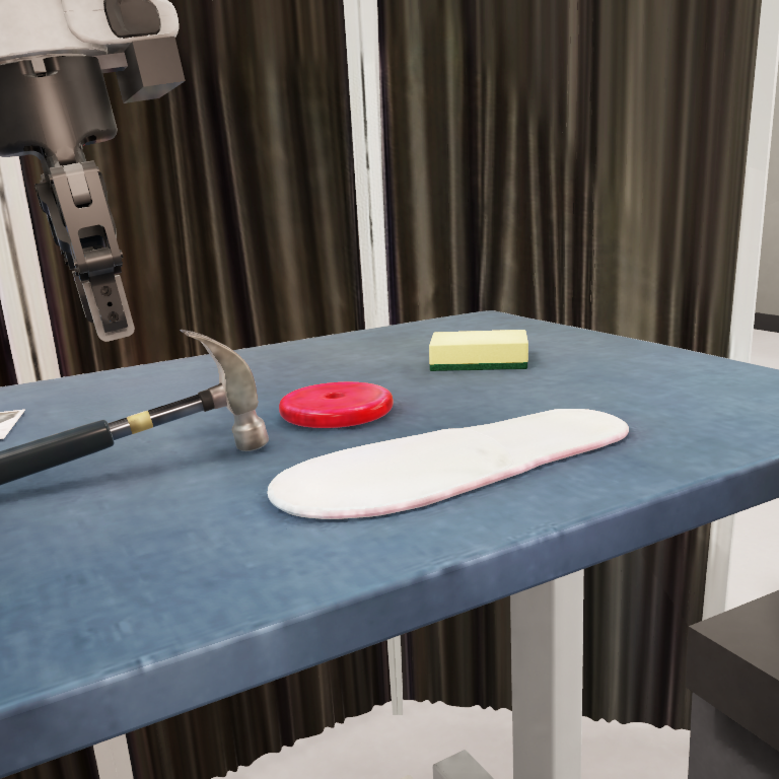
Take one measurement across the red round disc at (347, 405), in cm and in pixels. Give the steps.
True size ≈ 9.4 cm
Edge pixels: (278, 405), (392, 405)
Size in the image = 392 − 278 = 114 px
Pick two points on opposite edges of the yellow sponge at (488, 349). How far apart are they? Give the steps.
True size ≈ 9.7 cm
Edge pixels: (429, 351), (528, 349)
Size in the image = √((528 − 429)² + (351 − 349)²) = 99 px
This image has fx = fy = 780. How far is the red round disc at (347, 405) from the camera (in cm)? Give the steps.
Distance = focal length × true size / size in the image = 780 × 9.4 / 114 = 64.3 cm
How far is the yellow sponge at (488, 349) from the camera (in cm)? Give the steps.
Distance = focal length × true size / size in the image = 780 × 9.7 / 99 = 76.4 cm
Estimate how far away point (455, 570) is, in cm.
39.8
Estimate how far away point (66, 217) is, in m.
0.436
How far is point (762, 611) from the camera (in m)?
0.297
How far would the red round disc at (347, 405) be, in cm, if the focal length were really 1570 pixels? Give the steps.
Distance = focal length × true size / size in the image = 1570 × 9.4 / 114 = 129.5 cm
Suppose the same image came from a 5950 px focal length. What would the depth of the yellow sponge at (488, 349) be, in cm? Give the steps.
Distance = focal length × true size / size in the image = 5950 × 9.7 / 99 = 583.0 cm
